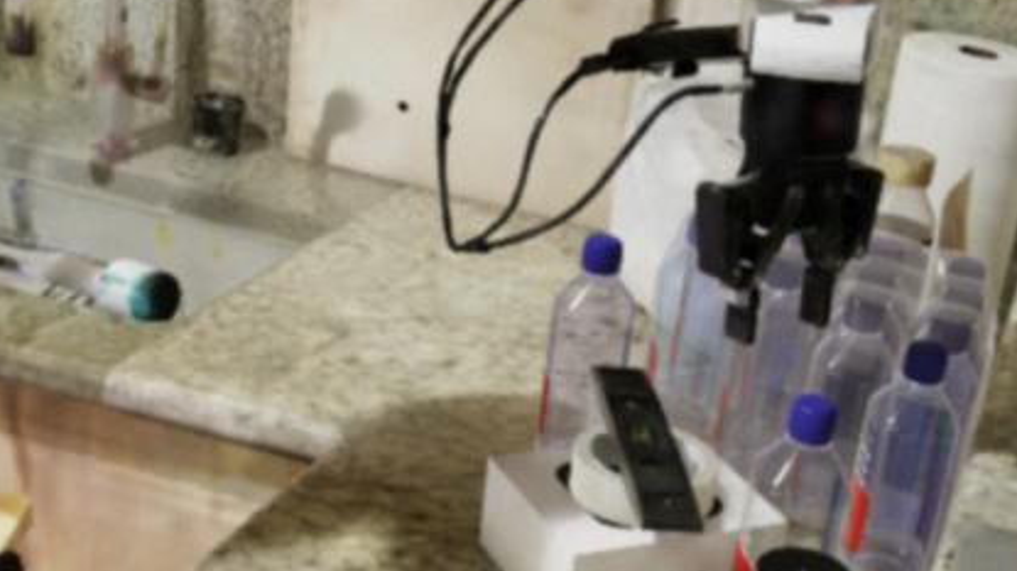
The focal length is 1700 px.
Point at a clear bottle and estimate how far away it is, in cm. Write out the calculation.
Location: (905, 469)
Opposite edges: (853, 473), (945, 494)
Apparent size = √((945 - 853)² + (494 - 473)²) = 94 px
True size ≈ 6.7 cm
Distance = focal length × true size / apparent size = 1700 × 6.7 / 94 = 121.2 cm
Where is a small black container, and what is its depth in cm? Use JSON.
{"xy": [221, 116], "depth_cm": 180.7}
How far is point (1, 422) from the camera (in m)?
1.424
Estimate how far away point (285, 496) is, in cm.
120.6
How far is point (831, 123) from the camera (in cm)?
100.5
